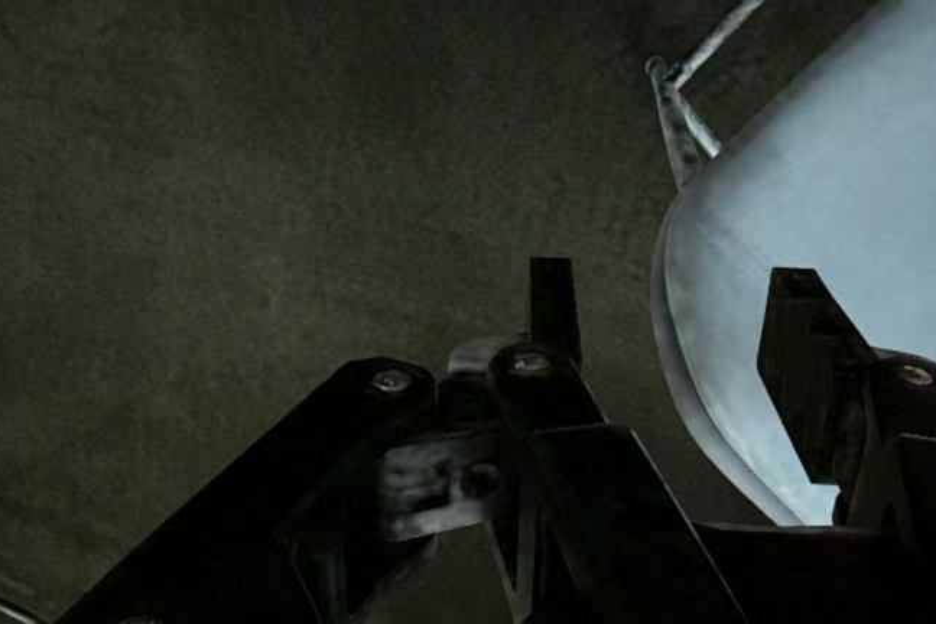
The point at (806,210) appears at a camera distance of 414 millimetres.
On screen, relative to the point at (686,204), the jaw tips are lower.
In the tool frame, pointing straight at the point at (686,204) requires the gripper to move down.
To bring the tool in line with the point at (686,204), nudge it right.
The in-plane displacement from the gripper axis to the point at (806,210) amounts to 101 millimetres to the right and 66 millimetres down.
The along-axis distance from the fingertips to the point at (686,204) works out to 255 millimetres.
